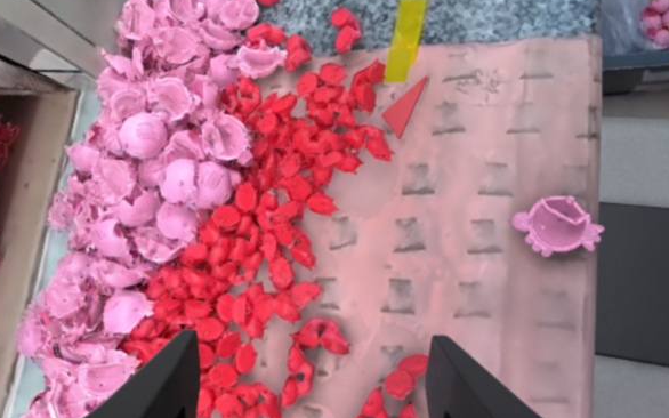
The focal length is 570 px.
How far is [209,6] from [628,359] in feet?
2.156

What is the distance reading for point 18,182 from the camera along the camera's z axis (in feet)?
1.313

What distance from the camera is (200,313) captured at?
32.0cm

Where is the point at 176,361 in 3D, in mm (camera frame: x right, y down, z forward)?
(-27, 26, 97)

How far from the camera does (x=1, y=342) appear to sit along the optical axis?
374mm

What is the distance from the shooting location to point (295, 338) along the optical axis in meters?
0.320

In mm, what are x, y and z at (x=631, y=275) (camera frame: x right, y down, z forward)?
(378, 84, 758)

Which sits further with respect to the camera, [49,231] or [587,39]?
[49,231]

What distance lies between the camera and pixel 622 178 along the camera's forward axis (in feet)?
2.608

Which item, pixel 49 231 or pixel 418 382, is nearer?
pixel 418 382

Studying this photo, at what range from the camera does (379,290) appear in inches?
12.72

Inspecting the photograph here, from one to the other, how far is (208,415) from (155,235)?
110 millimetres

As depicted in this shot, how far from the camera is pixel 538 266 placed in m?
0.305

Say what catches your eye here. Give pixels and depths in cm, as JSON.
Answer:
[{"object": "pink toy half shell", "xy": [559, 218], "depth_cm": 30.4}]

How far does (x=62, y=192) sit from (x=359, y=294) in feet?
0.719

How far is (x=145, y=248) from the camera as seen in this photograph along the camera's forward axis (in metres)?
0.336

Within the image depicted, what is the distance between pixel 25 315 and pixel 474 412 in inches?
13.80

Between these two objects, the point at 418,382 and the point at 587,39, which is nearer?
the point at 418,382
